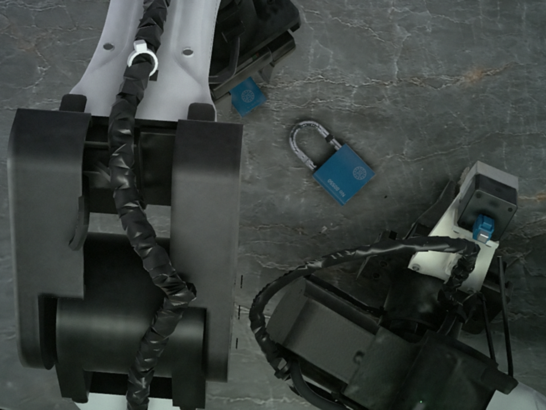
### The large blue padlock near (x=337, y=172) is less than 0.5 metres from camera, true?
No.

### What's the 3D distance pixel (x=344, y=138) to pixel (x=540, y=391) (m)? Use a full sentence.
As the crow flies, pixel (x=344, y=138) to pixel (x=540, y=391) is 0.252 metres.

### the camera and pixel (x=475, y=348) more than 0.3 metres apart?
Yes.

